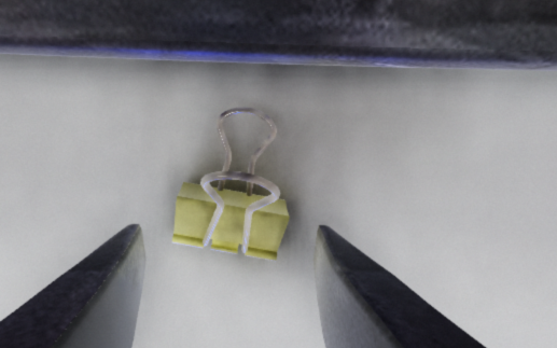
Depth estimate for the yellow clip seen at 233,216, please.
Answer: 9.1 cm
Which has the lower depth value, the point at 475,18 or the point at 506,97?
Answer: The point at 475,18
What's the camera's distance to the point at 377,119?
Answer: 10.3 cm
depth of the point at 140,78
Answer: 9.5 cm
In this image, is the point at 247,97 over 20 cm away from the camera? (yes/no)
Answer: No
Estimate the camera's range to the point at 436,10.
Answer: 8.4 cm
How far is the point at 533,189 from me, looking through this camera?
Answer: 11.0 cm
